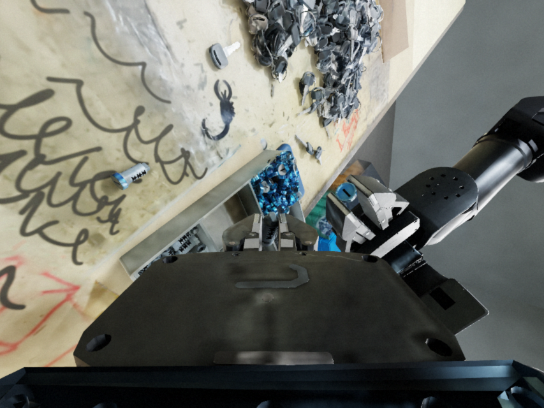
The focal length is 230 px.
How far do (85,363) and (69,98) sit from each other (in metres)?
0.23

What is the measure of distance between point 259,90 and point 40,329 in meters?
0.36

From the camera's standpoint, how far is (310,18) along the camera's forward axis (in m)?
0.36

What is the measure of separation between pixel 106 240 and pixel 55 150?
0.09 meters

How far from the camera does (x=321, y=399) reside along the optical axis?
0.02 metres

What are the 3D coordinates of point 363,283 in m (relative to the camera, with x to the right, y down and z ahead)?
(0.026, 0.023, 0.067)

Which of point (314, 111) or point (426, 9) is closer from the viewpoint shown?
point (314, 111)

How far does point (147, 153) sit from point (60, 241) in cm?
11.0

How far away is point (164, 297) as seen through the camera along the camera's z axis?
0.06m

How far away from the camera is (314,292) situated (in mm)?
63

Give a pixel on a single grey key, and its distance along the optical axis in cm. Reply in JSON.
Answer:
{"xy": [218, 51], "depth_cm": 26.9}

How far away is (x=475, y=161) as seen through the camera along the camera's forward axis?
1.236 feet

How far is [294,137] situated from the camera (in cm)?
41.6

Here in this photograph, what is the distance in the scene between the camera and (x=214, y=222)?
319 millimetres

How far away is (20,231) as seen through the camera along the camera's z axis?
0.18 metres

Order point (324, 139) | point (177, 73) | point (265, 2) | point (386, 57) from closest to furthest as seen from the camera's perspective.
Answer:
point (177, 73), point (265, 2), point (324, 139), point (386, 57)

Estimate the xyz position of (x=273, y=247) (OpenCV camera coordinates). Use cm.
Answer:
(0.1, 7.1, 37.3)

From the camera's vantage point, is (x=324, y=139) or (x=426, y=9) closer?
(x=324, y=139)
